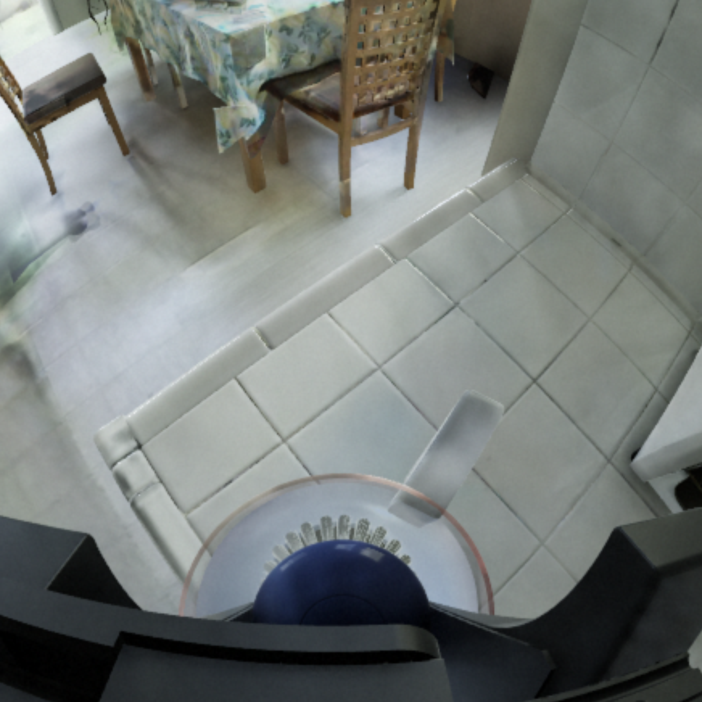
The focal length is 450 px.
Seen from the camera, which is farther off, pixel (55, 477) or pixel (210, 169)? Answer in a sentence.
Of pixel (55, 477) and pixel (210, 169), the one sitting further away is pixel (210, 169).
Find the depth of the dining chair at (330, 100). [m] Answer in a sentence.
By my estimate, the dining chair at (330, 100) is 1.33 m from the camera.
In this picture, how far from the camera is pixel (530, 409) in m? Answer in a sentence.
From the viewpoint of this photo, pixel (530, 409) is 0.40 m away.
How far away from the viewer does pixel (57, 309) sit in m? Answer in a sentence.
From the lens, pixel (57, 309) is about 1.48 m away.
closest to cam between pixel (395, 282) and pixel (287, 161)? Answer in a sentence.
Looking at pixel (395, 282) and pixel (287, 161), the camera sits closer to pixel (395, 282).
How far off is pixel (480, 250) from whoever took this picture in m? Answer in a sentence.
The estimated depth of pixel (480, 250) from the camera is 0.49 m.
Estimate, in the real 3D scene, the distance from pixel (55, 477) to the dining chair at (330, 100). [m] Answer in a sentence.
The real-world distance between pixel (55, 477) and the dining chair at (330, 100) is approximately 1.54 m.
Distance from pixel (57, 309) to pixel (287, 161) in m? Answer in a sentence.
The Euclidean distance from pixel (287, 161) to pixel (57, 309) measures 1.14 m.
